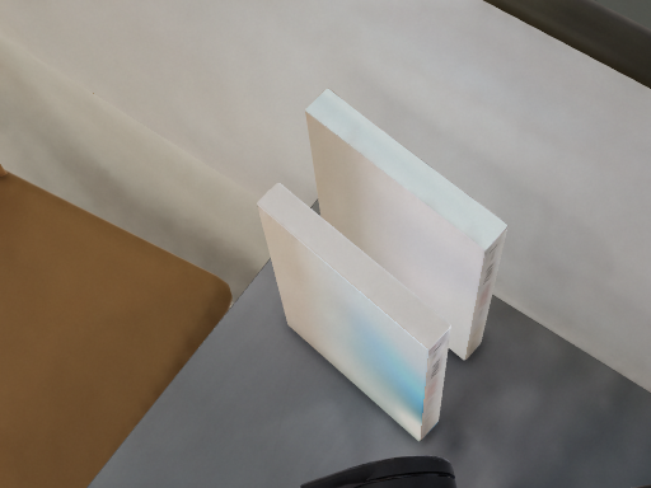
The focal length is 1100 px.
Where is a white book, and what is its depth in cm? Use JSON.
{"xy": [364, 296], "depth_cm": 69.1}
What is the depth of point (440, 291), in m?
0.822
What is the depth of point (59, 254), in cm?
127.1
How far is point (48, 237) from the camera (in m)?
1.281
